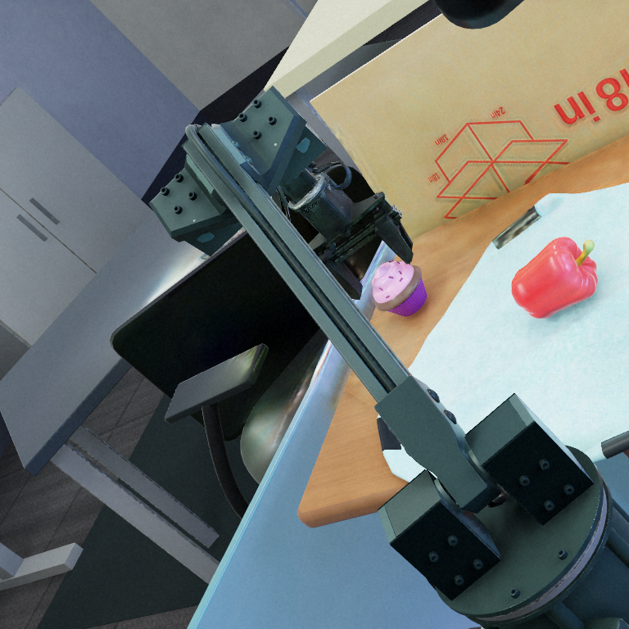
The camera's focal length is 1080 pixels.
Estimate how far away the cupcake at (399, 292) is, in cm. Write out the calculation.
Physical span ≈ 4.9 cm
Opposite edges: (399, 261), (399, 315)
Apparent span = 315 − 261 = 54 px
Distance from the camera = focal length × physical span ÷ apparent span = 1080 × 4.9 ÷ 54 = 98.0 cm
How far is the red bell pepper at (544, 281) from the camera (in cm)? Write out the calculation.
Physical span ≈ 6.4 cm
Opposite edges: (512, 297), (591, 258)
Apparent span = √((591 − 512)² + (297 − 258)²) = 88 px
Distance from the camera = focal length × physical span ÷ apparent span = 1080 × 6.4 ÷ 88 = 78.5 cm
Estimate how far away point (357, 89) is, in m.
1.03
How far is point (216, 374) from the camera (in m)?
1.46
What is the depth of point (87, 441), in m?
2.37
